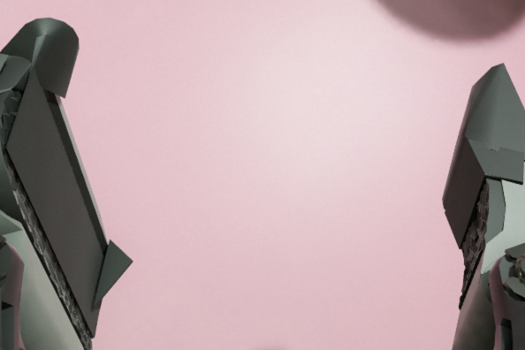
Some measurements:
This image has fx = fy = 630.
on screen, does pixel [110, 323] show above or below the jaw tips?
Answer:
below
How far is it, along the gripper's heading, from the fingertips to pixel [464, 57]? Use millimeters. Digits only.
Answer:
89
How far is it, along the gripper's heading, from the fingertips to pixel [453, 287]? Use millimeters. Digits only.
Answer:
8
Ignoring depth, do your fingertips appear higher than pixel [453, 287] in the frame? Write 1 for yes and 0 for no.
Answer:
1
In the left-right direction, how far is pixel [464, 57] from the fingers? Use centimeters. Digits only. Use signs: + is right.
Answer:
7.5
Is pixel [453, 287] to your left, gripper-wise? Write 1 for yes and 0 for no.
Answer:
0
